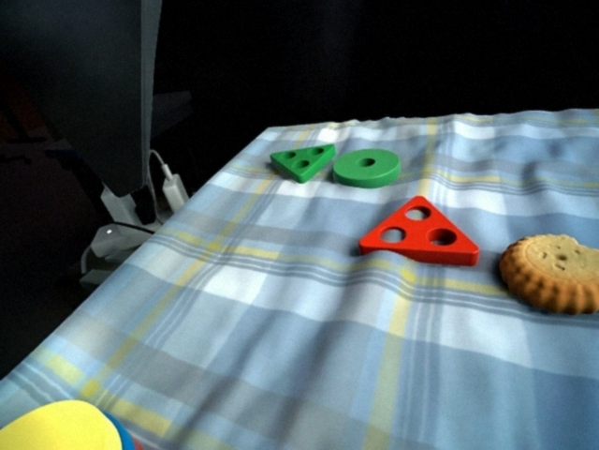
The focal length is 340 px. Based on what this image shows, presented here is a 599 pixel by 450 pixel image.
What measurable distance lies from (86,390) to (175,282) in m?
0.059

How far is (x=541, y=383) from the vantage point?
0.104m

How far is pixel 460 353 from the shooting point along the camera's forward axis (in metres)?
0.116

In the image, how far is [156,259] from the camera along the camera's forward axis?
194 millimetres

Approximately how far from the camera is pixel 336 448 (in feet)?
0.319

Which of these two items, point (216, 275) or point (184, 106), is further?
point (184, 106)

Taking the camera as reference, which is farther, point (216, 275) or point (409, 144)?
point (409, 144)

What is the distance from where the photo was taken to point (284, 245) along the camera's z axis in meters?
0.185

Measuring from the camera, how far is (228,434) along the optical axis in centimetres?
10.6

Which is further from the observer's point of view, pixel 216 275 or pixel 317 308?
pixel 216 275

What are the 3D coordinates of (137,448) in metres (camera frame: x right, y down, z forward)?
(-0.050, 0.069, 0.105)

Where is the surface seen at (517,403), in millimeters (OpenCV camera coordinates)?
(65, 53, 101)

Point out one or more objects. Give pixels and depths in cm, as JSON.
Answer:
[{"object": "red triangle", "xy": [426, 229], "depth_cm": 16.2}, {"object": "green triangle", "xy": [297, 162], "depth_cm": 25.1}, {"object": "round cookie", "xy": [570, 268], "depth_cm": 12.4}]

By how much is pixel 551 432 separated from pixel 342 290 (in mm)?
82

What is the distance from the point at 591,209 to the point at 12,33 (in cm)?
23.3

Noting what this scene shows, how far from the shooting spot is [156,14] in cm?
8.5

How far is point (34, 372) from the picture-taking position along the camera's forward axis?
0.143 meters

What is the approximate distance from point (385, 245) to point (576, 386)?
8.1 centimetres
